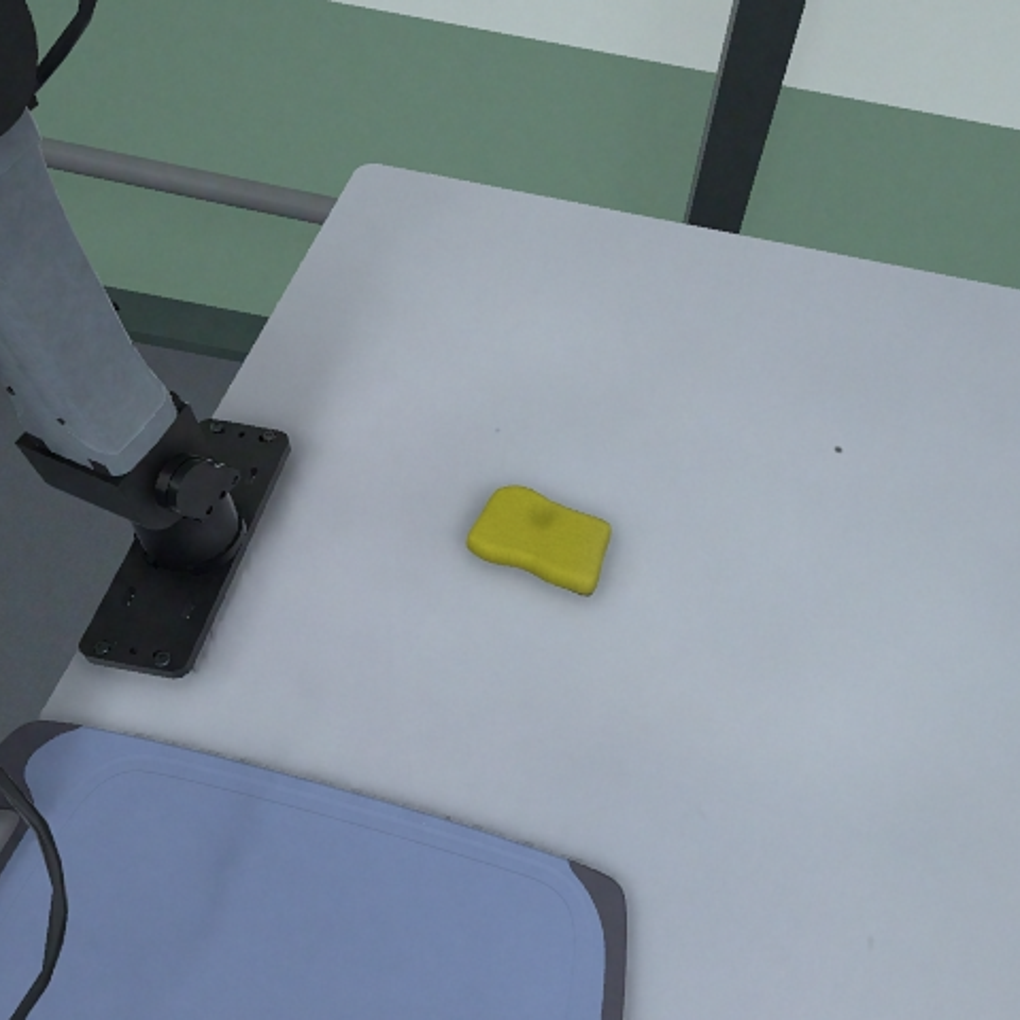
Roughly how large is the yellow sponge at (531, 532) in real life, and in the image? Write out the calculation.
Physical span ~ 9.3 cm
Endpoints: (480, 515), (603, 558)
Span in pixels = sqrt((603 - 480)**2 + (558 - 515)**2) = 130 px
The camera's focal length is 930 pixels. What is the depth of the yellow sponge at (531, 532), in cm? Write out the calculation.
Depth = focal length * physical span / span in pixels = 930 * 9.3 / 130 = 66.5 cm
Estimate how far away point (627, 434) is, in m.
0.748
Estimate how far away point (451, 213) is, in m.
0.889
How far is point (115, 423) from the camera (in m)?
0.477
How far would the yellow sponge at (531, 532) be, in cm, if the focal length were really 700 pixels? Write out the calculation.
Depth = focal length * physical span / span in pixels = 700 * 9.3 / 130 = 50.1 cm
